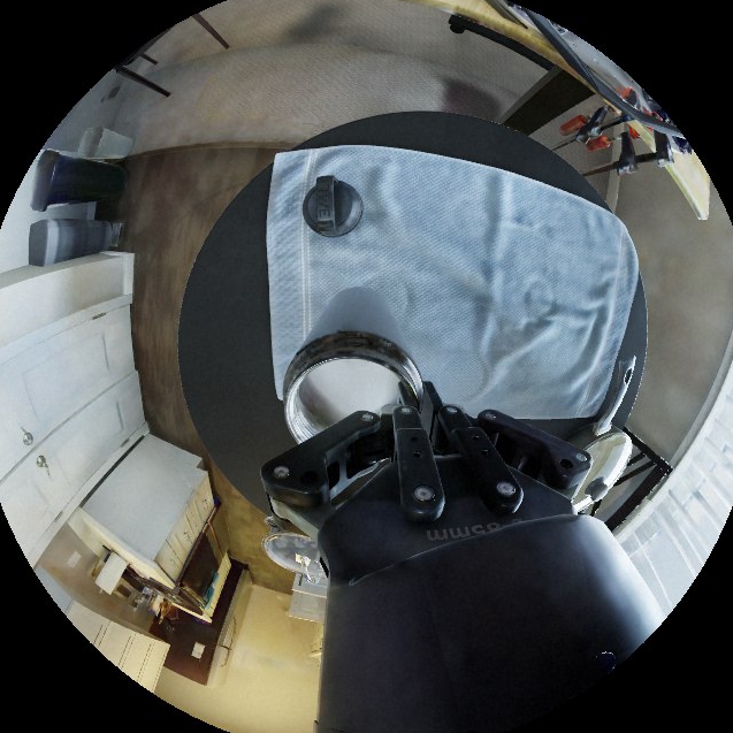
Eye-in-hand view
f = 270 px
The 3D distance between the frying pan @ column 596, row 429 and the black lid @ column 323, row 211 comes to 605 millimeters.
The 3D distance between the surface at column 429, row 328 and the surface at column 166, row 281 comes to 1432 millimeters.
The 3D distance between the surface at column 351, row 221 and the surface at column 335, row 124 comes to 989 millimeters.
The 3D distance between the surface at column 473, row 421 and the surface at column 565, row 436 comes to 539 millimeters.
